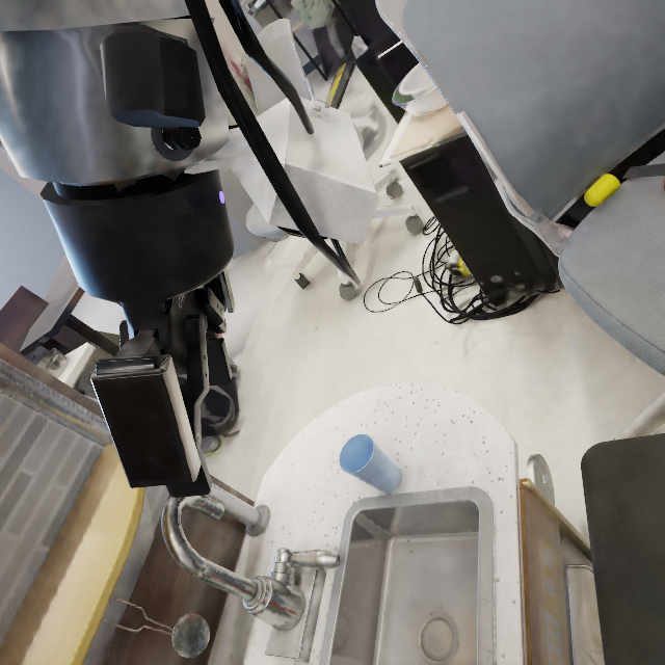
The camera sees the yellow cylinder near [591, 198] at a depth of 80.0 centimeters.
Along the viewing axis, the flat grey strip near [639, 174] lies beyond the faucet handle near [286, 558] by 23.6 centimeters.
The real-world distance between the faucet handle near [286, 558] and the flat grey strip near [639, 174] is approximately 76.9 centimeters.
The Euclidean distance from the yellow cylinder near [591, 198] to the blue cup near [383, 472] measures 56.9 centimeters.
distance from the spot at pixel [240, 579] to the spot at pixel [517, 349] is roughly 101.3 centimeters
